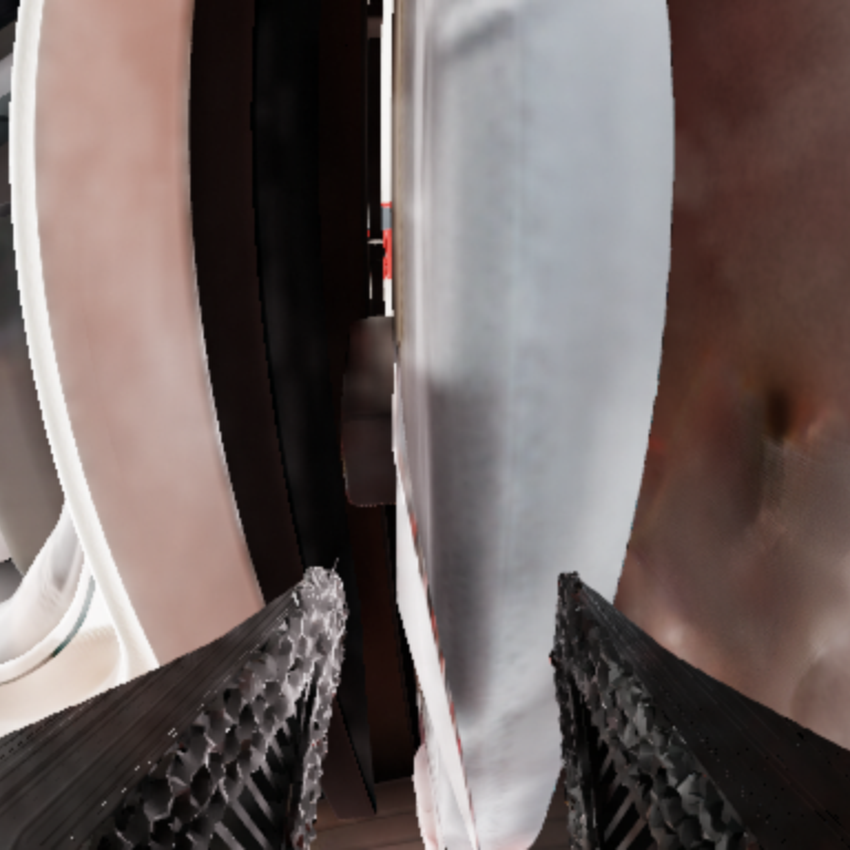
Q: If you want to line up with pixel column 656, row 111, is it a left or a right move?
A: Right.
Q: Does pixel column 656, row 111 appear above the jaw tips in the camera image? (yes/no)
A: Yes.
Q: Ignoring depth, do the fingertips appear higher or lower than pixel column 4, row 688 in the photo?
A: Higher.
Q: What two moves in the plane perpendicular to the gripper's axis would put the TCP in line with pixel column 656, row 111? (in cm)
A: 3.9 cm right, 9.1 cm up.
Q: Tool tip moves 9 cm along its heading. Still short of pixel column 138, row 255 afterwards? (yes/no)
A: No.
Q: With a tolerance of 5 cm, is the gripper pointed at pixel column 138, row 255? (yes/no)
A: No.
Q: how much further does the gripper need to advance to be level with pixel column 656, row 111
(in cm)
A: Approx. 2.1 cm.
